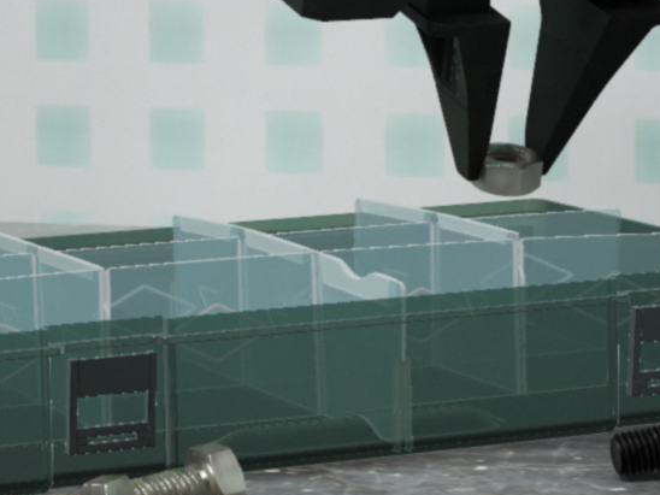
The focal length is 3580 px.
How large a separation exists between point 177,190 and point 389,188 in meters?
0.108

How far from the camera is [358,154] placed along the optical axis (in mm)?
1658

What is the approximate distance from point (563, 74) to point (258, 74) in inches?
16.88

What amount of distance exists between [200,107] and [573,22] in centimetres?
45.5

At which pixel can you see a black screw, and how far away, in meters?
[632, 457], 1.072 meters

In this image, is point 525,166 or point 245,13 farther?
point 245,13

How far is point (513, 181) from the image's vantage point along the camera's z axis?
4.148 feet

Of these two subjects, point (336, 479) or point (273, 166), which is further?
point (273, 166)

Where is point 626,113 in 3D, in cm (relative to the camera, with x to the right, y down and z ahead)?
(13.3, -6.0, 160.5)

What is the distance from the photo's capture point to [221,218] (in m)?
1.690

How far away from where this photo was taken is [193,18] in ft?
5.525

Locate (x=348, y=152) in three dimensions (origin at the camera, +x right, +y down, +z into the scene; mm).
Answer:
(9, -44, 1660)

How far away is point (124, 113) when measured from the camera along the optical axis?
170.3cm

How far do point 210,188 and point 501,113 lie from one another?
0.151 metres

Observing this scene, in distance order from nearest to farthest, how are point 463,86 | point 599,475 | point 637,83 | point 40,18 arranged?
point 599,475, point 463,86, point 637,83, point 40,18

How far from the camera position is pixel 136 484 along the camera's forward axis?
100.8cm

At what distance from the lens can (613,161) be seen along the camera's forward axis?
5.281ft

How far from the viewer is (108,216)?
5.619 ft
